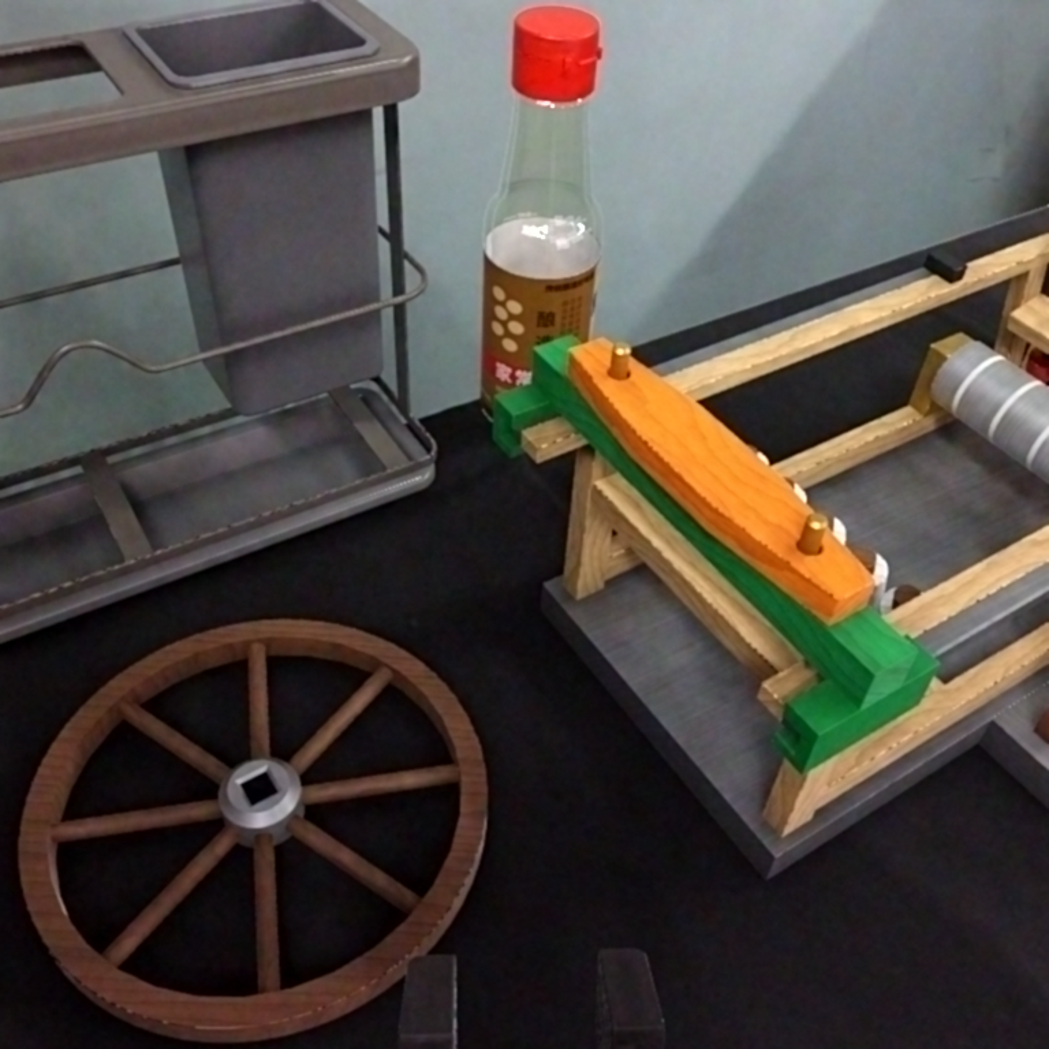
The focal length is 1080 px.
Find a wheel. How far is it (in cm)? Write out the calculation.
Location: (261, 824)
Opposite edges: (41, 937), (471, 722)
Size in the image = √((471 − 41)² + (937 − 722)²) = 481 px
Actual size ≈ 13.4 cm
Depth = focal length × actual size ÷ size in the image = 1080 × 13.4 ÷ 481 = 30.1 cm
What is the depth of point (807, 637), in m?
0.254
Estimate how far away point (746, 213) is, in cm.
96.2
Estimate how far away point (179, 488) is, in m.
0.432
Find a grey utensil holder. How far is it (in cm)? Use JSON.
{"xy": [155, 108], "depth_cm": 28.8}
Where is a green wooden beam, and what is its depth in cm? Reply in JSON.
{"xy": [877, 663], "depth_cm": 24.0}
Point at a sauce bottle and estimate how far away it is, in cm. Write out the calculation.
Location: (548, 171)
Opposite edges: (485, 213), (602, 214)
Size in the image = √((602 − 485)² + (214 − 213)²) = 117 px
Actual size ≈ 4.5 cm
Depth = focal length × actual size ÷ size in the image = 1080 × 4.5 ÷ 117 = 41.5 cm
